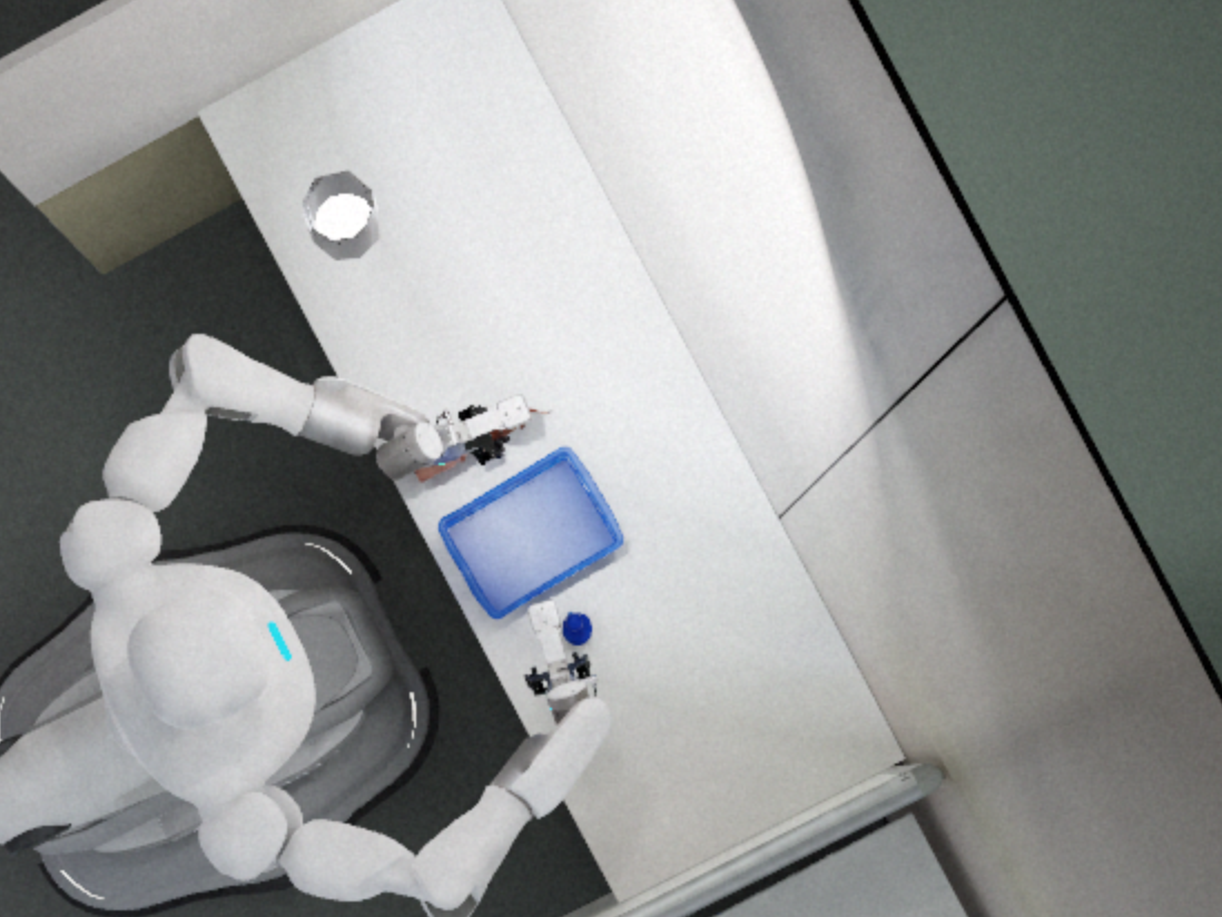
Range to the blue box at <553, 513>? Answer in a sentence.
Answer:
It's about 4.4 meters away.
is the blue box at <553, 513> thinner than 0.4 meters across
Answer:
yes
